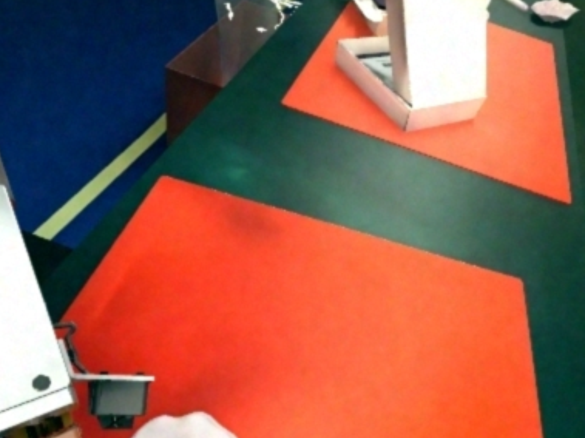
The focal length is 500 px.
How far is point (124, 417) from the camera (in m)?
0.232
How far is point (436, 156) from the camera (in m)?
0.603
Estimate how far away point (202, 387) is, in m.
0.352
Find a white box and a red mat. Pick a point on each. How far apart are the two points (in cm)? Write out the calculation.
White box: pixel (426, 30), depth ≈ 58.6 cm
Red mat: pixel (503, 145), depth ≈ 65.3 cm
Gap in the image plane ≈ 16.7 cm
Depth gap = 65.3 − 58.6 = 6.7 cm
Distance = √(gap in the image plane² + depth gap²) = √(16.7² + 6.7²) = 18.0 cm
